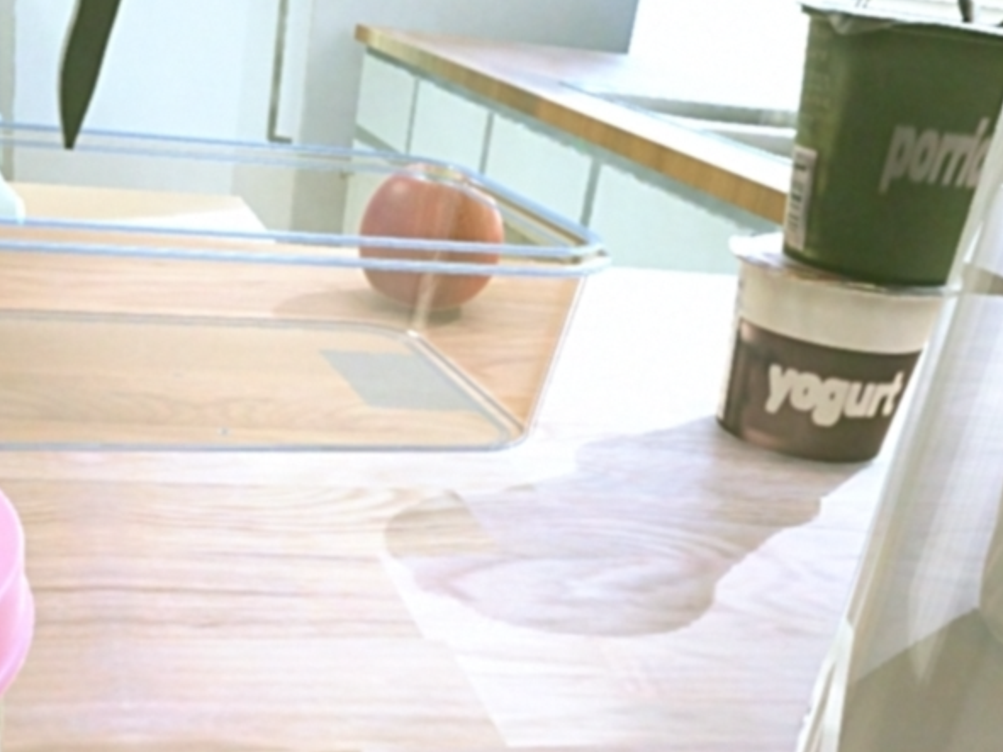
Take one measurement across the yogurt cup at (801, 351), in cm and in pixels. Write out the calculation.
Real span ≈ 7.0 cm
Opposite edges: (729, 328), (909, 386)
Span in the image = √((909 - 729)² + (386 - 328)²) = 189 px
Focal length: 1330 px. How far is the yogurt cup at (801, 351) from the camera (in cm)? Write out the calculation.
Distance = focal length × real span / span in the image = 1330 × 7.0 / 189 = 49.3 cm
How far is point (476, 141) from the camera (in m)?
1.99
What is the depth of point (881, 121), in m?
0.46
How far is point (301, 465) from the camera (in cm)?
44.9
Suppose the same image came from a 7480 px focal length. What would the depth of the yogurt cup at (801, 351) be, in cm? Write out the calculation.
Distance = focal length × real span / span in the image = 7480 × 7.0 / 189 = 277.0 cm
